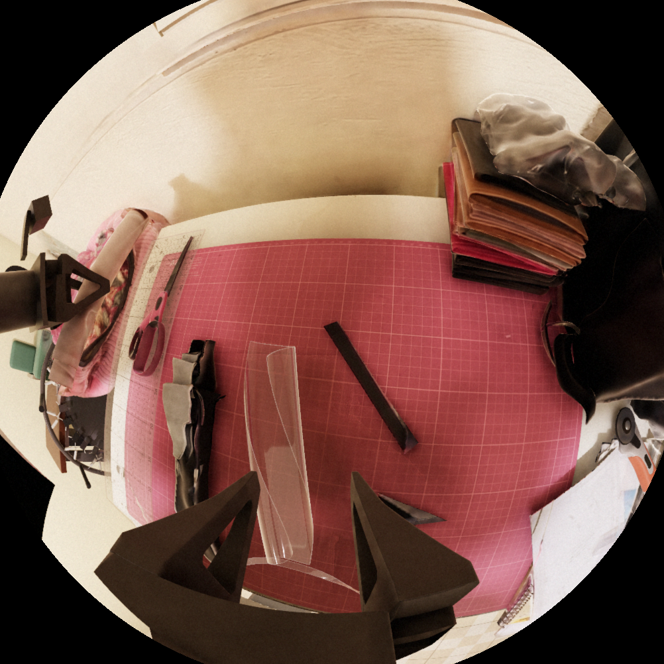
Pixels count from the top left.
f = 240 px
- i need the depth for the pink scissors located at <146, 338>
I need it in cm. Roughly is fine. Write numbers in words.
- twenty-seven centimetres
- I need to know if the folded tan sheet located at <562, 221> is closer than 8 centimetres to the camera. (yes/no)
- no
- checking depth order, the crumpled plastic bag located at <529, 146> or the clear plastic sheet located at <281, 523> nearer the camera?
- the crumpled plastic bag
- I want to know how far pixel <73, 352> is from the camera. I need it in cm. Roughly is fine. Write numbers in words.
- fifteen centimetres
